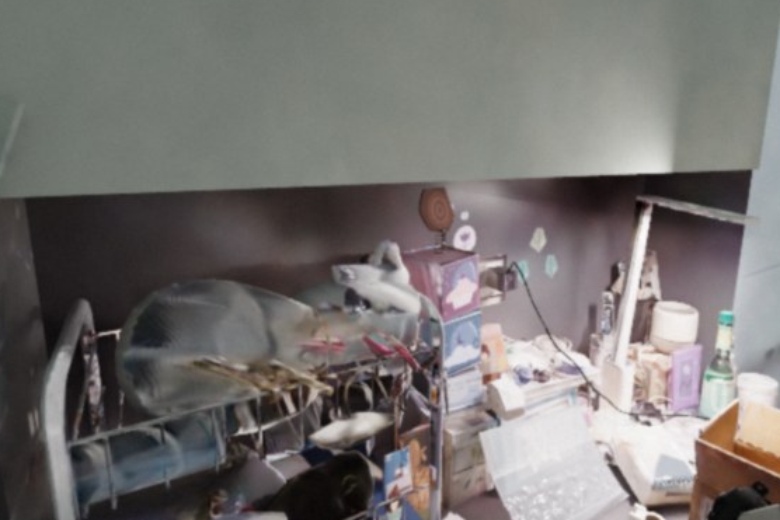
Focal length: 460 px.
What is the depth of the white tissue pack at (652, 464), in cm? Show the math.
True span ~ 10.2 cm
Edge pixels: (627, 481), (678, 448)
Span in the image = sqrt((678 - 627)**2 + (481 - 448)**2) = 61 px
Distance = focal length * true span / span in the image = 460 * 10.2 / 61 = 76.9 cm
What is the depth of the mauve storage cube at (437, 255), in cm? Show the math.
True span ~ 18.1 cm
Edge pixels: (419, 202), (459, 315)
Span in the image = sqrt((459 - 419)**2 + (315 - 202)**2) = 120 px
Distance = focal length * true span / span in the image = 460 * 18.1 / 120 = 69.4 cm
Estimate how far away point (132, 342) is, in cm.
41.3
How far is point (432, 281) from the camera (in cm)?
67.7
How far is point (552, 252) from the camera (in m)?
0.992
